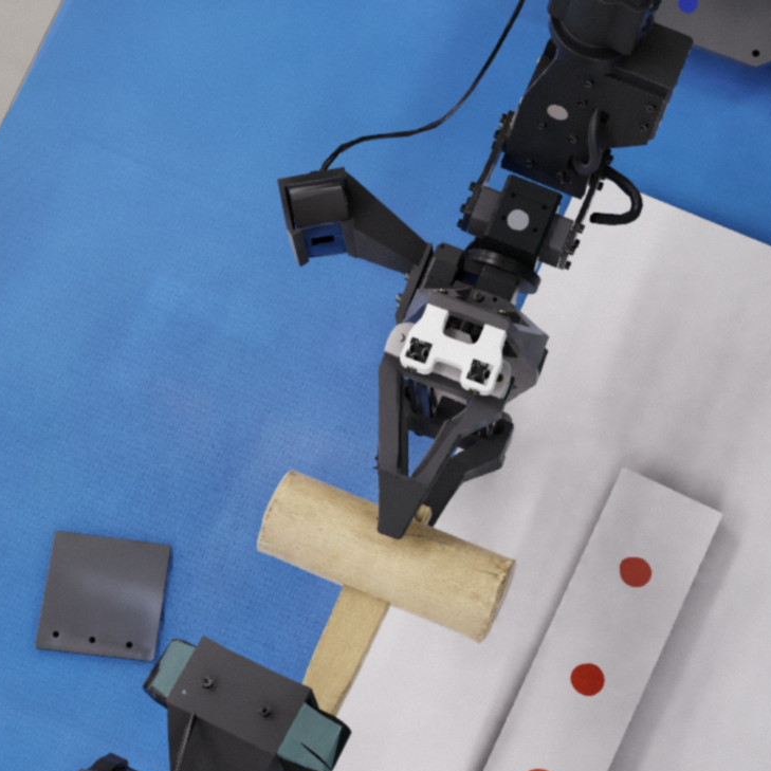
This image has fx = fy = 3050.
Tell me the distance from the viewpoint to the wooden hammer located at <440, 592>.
1.44 m
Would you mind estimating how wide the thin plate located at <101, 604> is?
0.06 m
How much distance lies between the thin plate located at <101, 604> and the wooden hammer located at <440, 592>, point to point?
0.23 m
